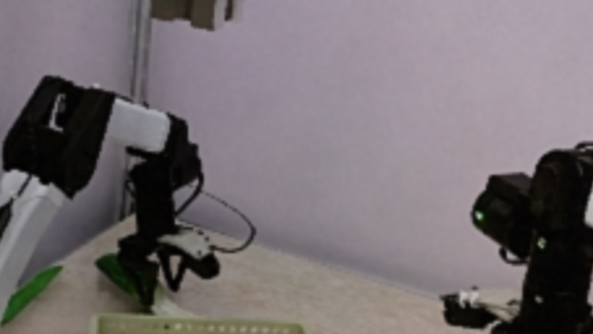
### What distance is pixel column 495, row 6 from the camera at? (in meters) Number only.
1.36

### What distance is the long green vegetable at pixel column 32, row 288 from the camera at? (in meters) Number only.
1.28

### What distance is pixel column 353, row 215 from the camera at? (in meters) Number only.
1.55

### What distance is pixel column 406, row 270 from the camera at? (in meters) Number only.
1.54

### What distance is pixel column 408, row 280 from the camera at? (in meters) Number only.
1.55

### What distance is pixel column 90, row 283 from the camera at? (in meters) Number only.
1.36

